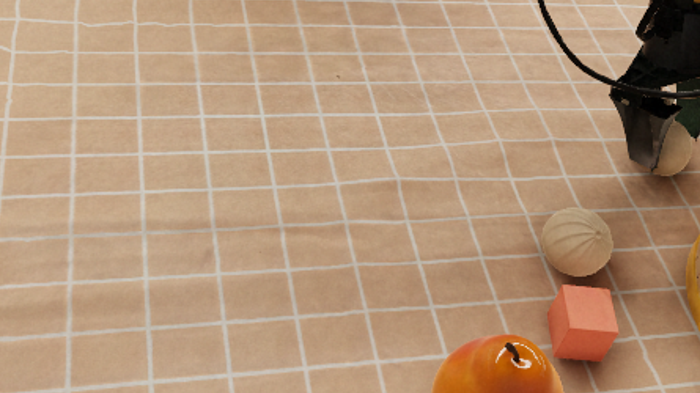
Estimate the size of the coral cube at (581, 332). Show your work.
True span ≈ 4.8 cm
Endpoints: (579, 359), (585, 287)
Span in pixels = sqrt((585 - 579)^2 + (359 - 287)^2) = 72 px
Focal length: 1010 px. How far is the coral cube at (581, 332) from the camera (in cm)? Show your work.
Depth = focal length * true span / span in pixels = 1010 * 4.8 / 72 = 67.3 cm
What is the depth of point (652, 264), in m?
0.771
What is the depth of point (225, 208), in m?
0.728
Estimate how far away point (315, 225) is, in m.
0.733
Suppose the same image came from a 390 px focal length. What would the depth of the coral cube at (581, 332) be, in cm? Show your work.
Depth = focal length * true span / span in pixels = 390 * 4.8 / 72 = 26.0 cm
